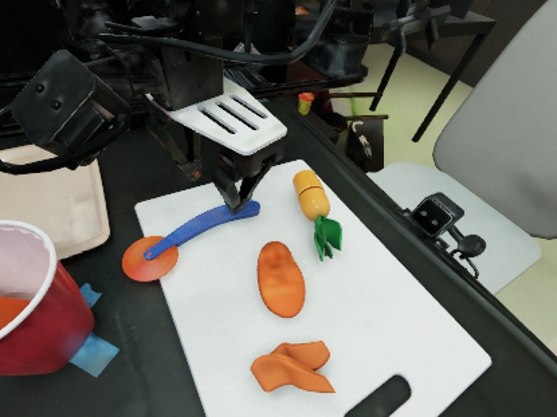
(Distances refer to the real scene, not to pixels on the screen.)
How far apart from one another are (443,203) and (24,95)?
0.420 m

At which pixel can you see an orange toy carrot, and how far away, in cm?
(316,199), 33.9 cm

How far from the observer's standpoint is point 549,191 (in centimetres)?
68.6

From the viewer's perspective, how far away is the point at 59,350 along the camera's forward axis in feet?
0.617

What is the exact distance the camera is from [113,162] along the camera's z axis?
392mm

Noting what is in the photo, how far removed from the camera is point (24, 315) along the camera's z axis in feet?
0.463

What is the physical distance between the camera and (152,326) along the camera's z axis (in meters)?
0.246

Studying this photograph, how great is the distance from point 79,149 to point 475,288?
0.429 metres

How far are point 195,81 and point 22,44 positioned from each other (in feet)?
1.970

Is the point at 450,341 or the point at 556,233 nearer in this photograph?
the point at 450,341

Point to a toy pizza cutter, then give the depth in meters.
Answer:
(156, 264), 0.277 meters

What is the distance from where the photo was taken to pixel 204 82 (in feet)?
0.605

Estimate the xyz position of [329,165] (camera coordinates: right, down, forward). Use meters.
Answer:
(0.085, -0.072, 0.466)

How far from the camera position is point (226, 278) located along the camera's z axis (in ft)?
0.943

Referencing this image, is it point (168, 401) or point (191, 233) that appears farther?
point (191, 233)

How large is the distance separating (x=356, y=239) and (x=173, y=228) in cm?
24.1

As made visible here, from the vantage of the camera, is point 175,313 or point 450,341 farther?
point 450,341

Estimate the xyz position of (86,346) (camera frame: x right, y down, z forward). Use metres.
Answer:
(-0.179, 0.129, 0.223)

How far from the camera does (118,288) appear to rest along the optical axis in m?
0.265
